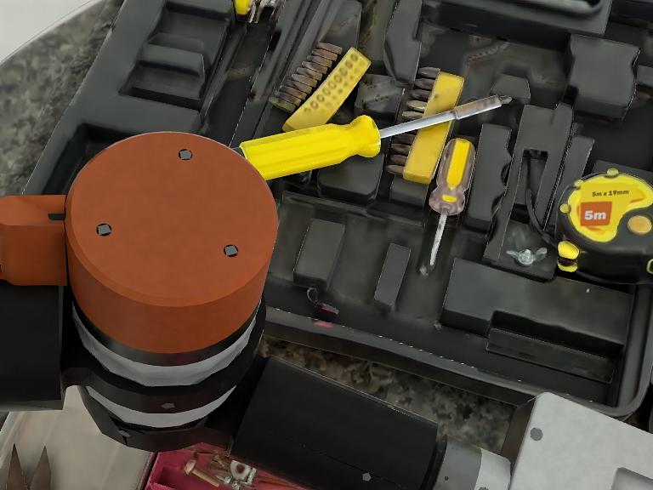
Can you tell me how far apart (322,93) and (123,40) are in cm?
15.7

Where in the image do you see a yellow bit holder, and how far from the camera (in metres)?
(356, 69), 0.666 metres

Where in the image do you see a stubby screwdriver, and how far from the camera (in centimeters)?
(456, 179), 61.7 centimeters

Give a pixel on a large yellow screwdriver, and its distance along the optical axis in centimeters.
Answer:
[343, 139], 61.1 centimeters

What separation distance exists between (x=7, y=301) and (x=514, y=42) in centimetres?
48.9

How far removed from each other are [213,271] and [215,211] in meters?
0.02

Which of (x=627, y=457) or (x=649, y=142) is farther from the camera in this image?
(x=649, y=142)

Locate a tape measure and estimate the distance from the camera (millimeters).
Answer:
(609, 218), 568 millimeters

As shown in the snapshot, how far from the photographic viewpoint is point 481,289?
58.4 centimetres

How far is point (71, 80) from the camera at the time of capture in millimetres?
710

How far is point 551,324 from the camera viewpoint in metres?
0.57

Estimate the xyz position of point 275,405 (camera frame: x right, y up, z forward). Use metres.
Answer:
(-0.020, -0.065, 0.384)

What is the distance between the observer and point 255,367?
1.331 ft

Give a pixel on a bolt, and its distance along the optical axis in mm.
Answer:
[190,469], 526 mm

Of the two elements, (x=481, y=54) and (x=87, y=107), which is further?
(x=481, y=54)

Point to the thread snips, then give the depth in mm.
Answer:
(42, 483), 549 mm

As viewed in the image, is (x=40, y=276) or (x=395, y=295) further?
(x=395, y=295)

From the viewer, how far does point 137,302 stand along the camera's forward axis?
0.29 meters

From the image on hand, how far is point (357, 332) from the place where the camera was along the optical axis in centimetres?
56.6

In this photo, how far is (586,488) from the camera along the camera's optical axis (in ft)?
1.28

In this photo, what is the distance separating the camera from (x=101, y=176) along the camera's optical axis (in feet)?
1.02

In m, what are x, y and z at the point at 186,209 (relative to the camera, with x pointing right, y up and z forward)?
(-0.046, 0.011, 0.310)

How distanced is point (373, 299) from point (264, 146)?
11.8 cm
